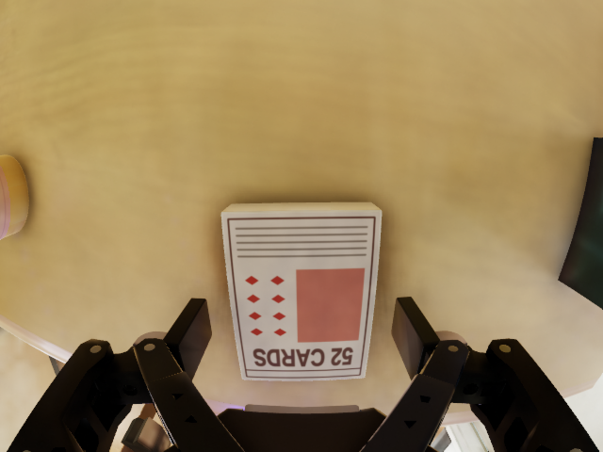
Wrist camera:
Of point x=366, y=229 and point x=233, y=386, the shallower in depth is point x=366, y=229.
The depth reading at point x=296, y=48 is 11 centimetres.
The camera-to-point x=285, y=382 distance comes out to 16 centimetres.
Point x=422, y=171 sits 13 centimetres from the camera.
